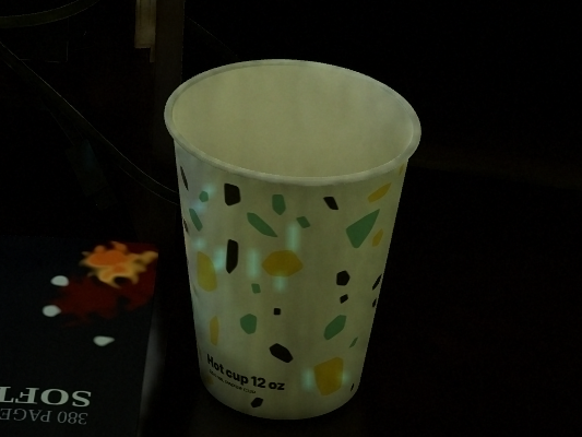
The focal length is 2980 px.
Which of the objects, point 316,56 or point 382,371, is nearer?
point 382,371

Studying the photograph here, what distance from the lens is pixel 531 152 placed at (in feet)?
4.120

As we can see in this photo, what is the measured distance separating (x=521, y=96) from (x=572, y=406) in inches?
8.95

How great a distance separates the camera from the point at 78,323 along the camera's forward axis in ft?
3.524

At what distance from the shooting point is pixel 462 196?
4.043ft

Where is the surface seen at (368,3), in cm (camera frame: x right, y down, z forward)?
(3.5, -9.8, 136.5)

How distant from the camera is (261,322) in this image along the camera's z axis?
1058mm

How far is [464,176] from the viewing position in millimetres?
1246

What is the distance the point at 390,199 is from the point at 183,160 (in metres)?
0.073

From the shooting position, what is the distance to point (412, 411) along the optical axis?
43.19 inches

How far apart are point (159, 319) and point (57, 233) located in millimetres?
108

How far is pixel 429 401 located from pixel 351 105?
114 mm

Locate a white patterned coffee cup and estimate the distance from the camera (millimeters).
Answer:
(259, 129), 1097 millimeters

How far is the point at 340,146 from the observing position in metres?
1.096

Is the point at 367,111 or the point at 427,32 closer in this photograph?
the point at 367,111

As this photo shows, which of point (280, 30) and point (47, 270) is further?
point (280, 30)

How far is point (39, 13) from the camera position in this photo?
3.656 ft

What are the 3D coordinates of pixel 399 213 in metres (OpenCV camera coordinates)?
(0.044, -0.002, 1.218)
